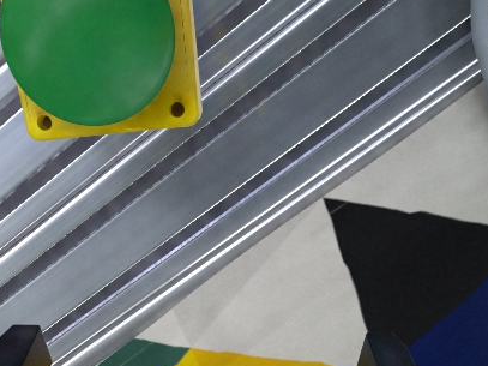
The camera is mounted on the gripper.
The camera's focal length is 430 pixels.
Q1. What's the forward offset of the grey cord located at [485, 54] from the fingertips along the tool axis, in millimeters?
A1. About 143 mm.

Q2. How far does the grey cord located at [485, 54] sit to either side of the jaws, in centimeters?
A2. 14 cm to the right to line up with the grey cord located at [485, 54].

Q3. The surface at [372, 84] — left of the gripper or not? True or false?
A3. false

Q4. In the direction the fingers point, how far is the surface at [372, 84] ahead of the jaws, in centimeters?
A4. The surface at [372, 84]: 16 cm.

